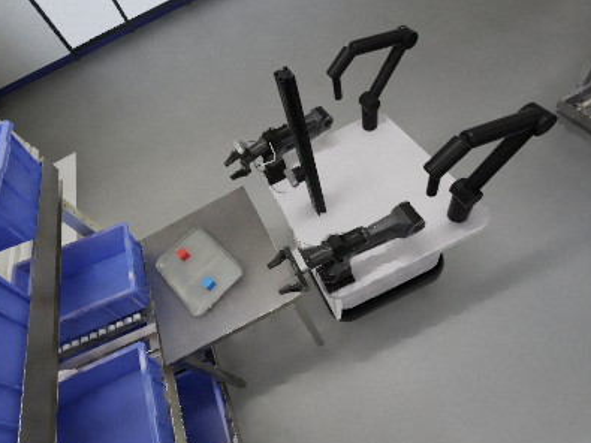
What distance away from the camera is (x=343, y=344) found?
5.827ft

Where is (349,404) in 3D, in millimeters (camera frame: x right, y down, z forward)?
(262, 916, 1616)

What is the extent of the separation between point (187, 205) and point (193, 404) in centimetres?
153.5

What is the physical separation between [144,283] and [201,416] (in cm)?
72.4

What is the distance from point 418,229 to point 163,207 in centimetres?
219.1

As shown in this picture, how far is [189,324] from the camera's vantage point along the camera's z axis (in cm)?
116.3

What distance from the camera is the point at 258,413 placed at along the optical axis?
166.3 centimetres

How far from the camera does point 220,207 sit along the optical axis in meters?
1.447

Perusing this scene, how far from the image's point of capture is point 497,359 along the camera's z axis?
161.5cm

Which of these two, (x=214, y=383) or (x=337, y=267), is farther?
(x=214, y=383)

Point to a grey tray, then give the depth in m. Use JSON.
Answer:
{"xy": [193, 268], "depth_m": 1.289}

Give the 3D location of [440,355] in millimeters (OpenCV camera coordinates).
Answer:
(719, 673, 1667)

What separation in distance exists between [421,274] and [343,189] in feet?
2.233

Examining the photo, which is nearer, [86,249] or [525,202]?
[86,249]

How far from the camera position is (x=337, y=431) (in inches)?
61.53

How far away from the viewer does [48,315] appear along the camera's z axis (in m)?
0.713

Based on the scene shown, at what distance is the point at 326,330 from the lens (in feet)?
6.023

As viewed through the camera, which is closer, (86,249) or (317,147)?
(86,249)
